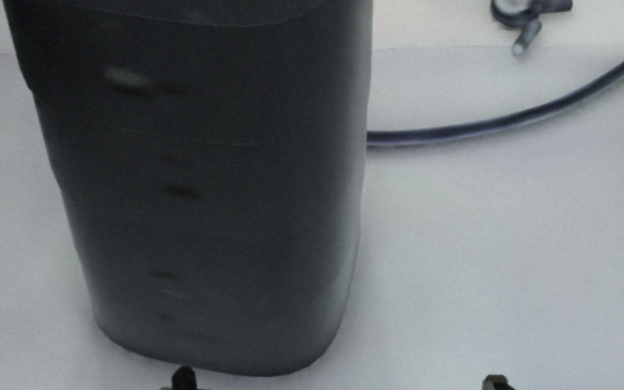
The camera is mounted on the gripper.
viewer distance to the dark grey tapered column near (120, 169)	0.299 m
the dark cable near (600, 84) z-depth	0.434 m
depth to the spot at pixel (13, 92)	0.440 m
the dark grey tapered column near (120, 169)–the spot at pixel (54, 260) distance	0.114 m
the small round pronged fitting near (524, 10) or the spot at pixel (116, 243) in front	the spot at pixel (116, 243)
